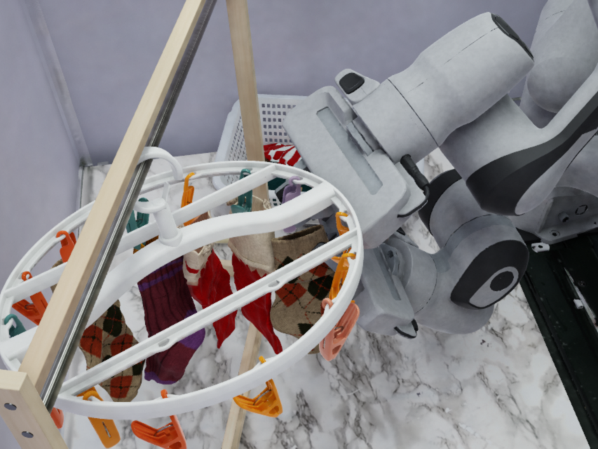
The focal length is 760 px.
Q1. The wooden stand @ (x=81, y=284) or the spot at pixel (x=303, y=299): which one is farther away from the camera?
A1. the spot at pixel (x=303, y=299)

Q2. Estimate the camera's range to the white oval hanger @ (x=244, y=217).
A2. 70.2 centimetres

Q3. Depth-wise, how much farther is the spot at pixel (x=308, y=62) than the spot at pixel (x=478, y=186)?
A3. 61.5 centimetres

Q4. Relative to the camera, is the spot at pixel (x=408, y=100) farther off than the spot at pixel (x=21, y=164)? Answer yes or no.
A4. no

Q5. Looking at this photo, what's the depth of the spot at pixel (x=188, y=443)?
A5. 106.8 centimetres

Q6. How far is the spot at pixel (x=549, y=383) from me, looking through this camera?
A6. 110.4 centimetres

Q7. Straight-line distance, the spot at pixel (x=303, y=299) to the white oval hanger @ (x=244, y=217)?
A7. 23.3 centimetres

